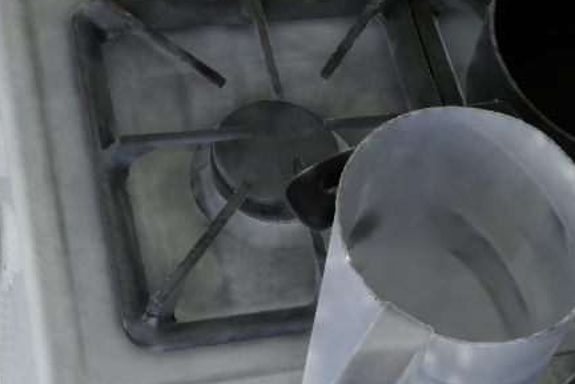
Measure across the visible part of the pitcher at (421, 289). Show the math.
Actual span ~ 11.9 cm
Endpoints: (324, 272), (574, 317)
Apparent span = sqrt((574 - 324)**2 + (317 - 272)**2) = 254 px
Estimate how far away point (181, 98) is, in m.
0.959
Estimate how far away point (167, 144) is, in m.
0.870
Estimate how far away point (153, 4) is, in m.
0.952
